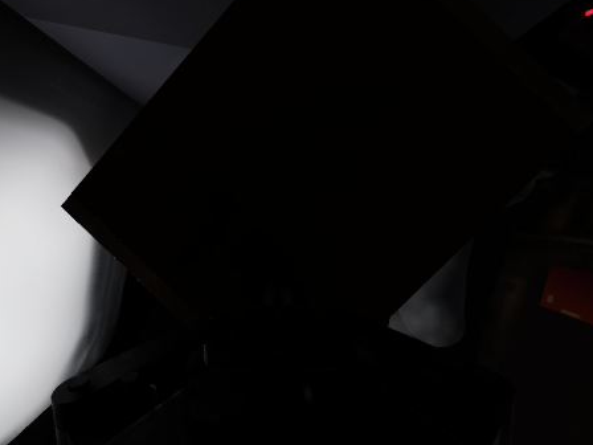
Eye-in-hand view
(1) how much deeper in the frame is the surface at (197,248) than the surface at (330,318)
In m, please. Use a full sentence.
Solution: The depth offset of the surface at (197,248) relative to the surface at (330,318) is 0.049 metres.
(2) Could you estimate how far the surface at (450,158) is from the camera in m? Use a full sentence.
Solution: The surface at (450,158) appears at a camera distance of 0.159 metres.
(3) Is the camera closer to the surface at (454,330) than to the surface at (143,403)? True or false?
Solution: False.
(4) How far from the camera would you say the surface at (326,143) is in m? Use a full sentence.
Solution: Measured from the camera, the surface at (326,143) is 0.154 metres away.
(5) Calculate the distance from the surface at (454,330) to the surface at (450,158). In m, please. Use a full sentence.
Solution: A string stretched from the surface at (454,330) to the surface at (450,158) would measure 0.438 metres.
